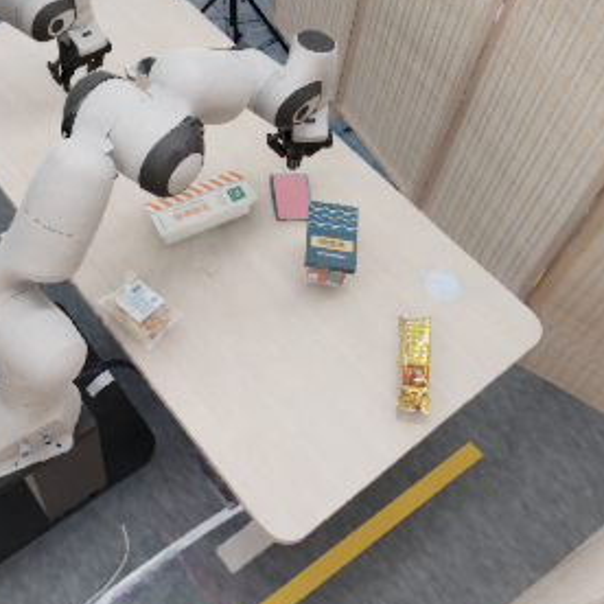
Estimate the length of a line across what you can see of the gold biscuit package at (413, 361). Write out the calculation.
Physical size ≈ 17.4 cm
Endpoints: (413, 320), (413, 411)
Size in the image = 411 − 320 = 91 px
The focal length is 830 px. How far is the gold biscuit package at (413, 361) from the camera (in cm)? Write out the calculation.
Depth = focal length × physical size ÷ size in the image = 830 × 17.4 ÷ 91 = 158.7 cm
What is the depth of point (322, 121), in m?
1.50
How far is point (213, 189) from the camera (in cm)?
173.5
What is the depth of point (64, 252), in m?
1.10
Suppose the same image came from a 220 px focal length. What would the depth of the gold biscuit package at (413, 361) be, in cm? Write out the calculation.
Depth = focal length × physical size ÷ size in the image = 220 × 17.4 ÷ 91 = 42.1 cm
